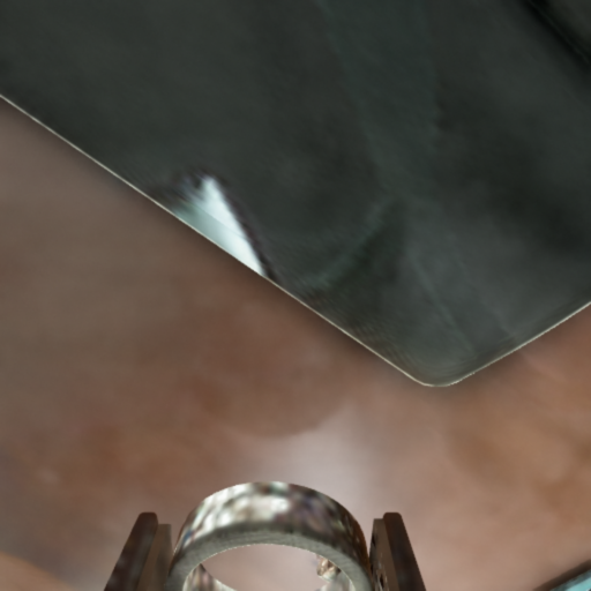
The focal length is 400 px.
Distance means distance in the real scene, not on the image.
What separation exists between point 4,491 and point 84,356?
63mm

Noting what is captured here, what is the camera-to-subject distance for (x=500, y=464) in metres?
0.124

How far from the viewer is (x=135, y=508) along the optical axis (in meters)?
0.134

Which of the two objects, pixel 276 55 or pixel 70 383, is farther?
pixel 70 383

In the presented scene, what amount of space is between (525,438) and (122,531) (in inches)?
5.29

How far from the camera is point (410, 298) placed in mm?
89

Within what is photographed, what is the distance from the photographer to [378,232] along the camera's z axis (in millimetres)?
81

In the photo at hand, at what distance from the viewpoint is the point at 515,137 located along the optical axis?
6.8cm

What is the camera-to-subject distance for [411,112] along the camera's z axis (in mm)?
68

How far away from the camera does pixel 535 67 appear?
64 millimetres

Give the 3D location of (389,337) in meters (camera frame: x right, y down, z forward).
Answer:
(0.023, 0.010, 0.098)

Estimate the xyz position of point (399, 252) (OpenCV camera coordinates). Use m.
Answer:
(0.021, -0.009, 0.083)

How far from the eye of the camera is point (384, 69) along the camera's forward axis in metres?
0.065

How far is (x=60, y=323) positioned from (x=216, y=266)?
0.046m

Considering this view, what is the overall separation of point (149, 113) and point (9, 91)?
0.030 meters

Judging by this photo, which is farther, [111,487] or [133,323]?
[111,487]

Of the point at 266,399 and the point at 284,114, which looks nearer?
the point at 284,114

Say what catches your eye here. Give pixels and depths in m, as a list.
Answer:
- shiny ring [284,515]: 0.080 m
